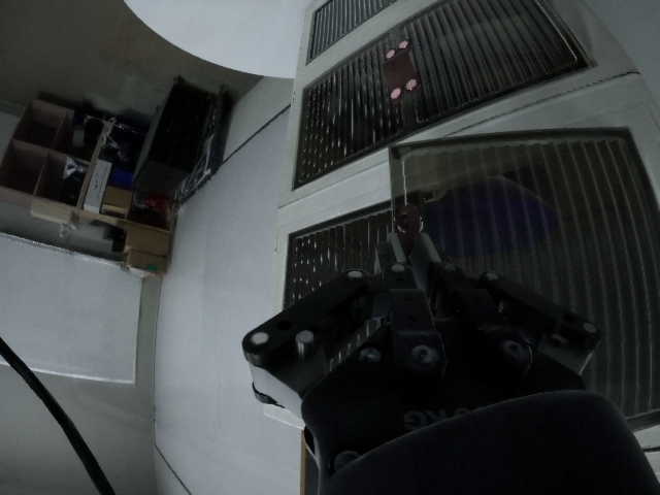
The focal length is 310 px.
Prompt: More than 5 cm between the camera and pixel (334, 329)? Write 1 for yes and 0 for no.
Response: 1

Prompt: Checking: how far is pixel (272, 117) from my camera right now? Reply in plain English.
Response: The z-distance from the camera to pixel (272, 117) is 130.8 cm.

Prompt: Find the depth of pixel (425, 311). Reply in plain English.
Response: Pixel (425, 311) lies at roughly 9.1 cm from the camera.

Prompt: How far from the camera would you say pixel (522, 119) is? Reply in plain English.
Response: From the viewpoint of this photo, pixel (522, 119) is 21.0 cm away.

